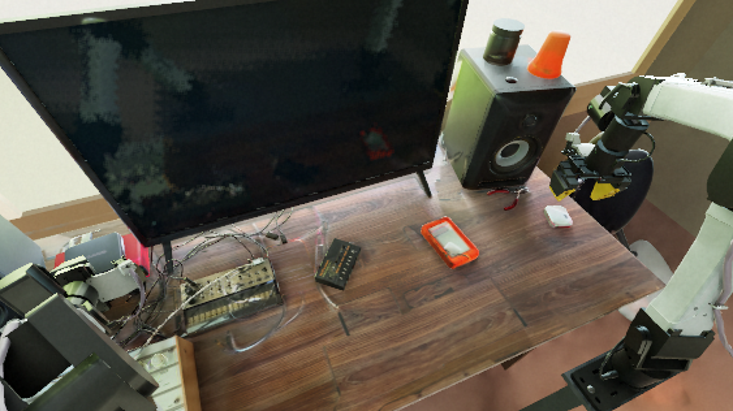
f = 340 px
The camera depth at the speaker at 482,106 is 0.761 m.
The black television at 353,74 sits 0.632 m from the camera.
Comparing the orange cone at 553,51 and the small white case at 553,219, the more distant object is the small white case.
The distance separating the jar at 495,55 and the speaker at 482,106 is roughly 0.118 m.
